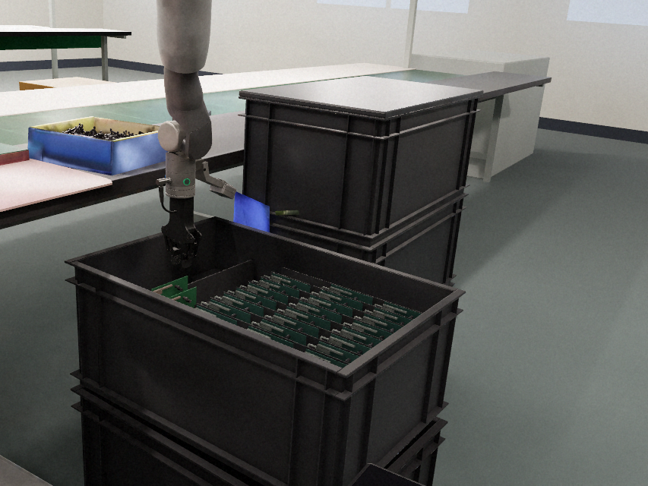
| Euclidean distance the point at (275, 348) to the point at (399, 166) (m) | 0.68 |
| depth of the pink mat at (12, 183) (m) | 1.26 |
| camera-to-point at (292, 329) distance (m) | 1.23 |
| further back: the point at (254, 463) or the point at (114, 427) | point at (114, 427) |
